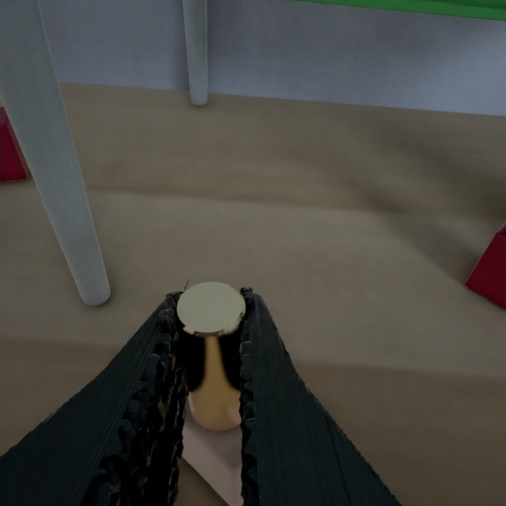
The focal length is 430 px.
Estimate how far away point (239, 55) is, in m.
0.305
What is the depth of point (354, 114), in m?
0.311
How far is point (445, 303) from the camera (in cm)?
18.9
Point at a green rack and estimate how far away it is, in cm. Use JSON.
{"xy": [31, 120], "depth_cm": 11.8}
